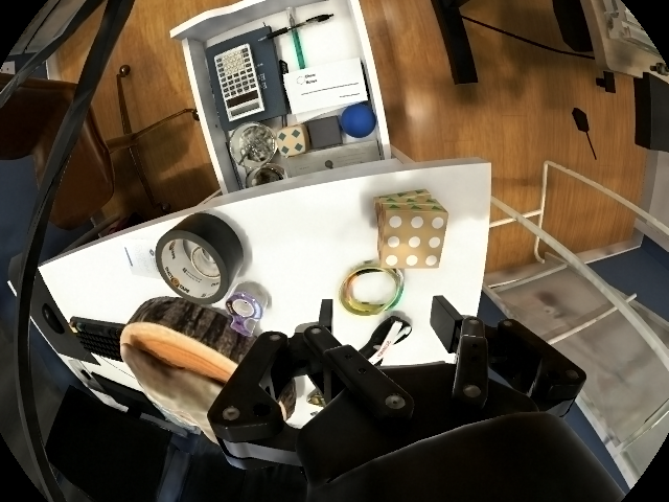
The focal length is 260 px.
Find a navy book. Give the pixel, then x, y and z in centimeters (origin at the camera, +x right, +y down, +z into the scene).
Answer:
(271, 63), at (-11.1, -32.9, 36.9)

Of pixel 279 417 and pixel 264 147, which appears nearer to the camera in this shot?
pixel 279 417

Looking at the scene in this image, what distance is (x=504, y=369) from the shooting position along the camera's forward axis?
10.6 centimetres

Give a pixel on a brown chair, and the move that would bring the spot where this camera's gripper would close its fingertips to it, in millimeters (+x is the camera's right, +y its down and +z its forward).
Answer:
(78, 190), offset (-863, -233, 379)

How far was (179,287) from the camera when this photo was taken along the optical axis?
0.276m

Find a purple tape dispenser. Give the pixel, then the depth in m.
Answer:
(252, 310), 0.326 m

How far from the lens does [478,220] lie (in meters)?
0.266

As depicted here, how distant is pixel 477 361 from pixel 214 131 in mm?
515

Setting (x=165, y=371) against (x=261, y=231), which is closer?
(x=261, y=231)

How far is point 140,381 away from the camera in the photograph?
27.8cm

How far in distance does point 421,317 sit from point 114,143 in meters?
1.150

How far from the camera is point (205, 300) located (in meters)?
0.279

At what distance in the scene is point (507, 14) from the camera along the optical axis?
0.577 m

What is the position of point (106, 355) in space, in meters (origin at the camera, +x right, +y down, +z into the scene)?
(-0.549, 0.250, 0.426)

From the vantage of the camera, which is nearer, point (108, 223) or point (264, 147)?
point (264, 147)

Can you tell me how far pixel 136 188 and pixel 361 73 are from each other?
1.239 m

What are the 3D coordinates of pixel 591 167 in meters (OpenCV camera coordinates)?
(1.329, -0.430, 0.843)

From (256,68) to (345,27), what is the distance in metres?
0.178

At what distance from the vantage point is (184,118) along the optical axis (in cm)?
87.8

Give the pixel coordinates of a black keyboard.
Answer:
[109,335]

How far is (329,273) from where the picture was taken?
0.310 m
